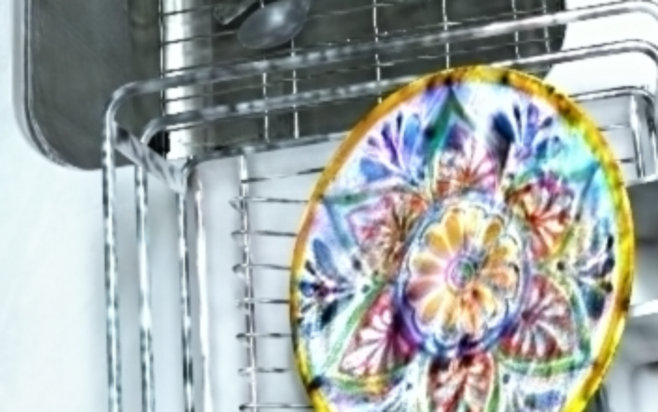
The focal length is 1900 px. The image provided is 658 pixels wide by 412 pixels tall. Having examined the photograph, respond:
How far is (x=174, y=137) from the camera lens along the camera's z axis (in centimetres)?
164.3

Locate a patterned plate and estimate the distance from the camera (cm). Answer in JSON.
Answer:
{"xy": [511, 274], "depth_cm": 117.4}

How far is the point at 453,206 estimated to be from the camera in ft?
3.983

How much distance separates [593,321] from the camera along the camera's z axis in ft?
3.674

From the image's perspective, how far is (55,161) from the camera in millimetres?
1423

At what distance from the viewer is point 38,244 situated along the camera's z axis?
138.4 centimetres

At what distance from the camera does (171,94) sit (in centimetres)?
165.5

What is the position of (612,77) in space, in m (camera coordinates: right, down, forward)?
(0.194, -0.088, 1.297)

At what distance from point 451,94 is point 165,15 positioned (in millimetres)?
501

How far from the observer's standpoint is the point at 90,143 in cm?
153.2

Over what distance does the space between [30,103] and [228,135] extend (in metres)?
0.237

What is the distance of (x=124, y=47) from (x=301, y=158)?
337mm

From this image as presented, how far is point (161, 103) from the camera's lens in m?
1.637

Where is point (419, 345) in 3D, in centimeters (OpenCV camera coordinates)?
(5.8, 8.9, 121.1)
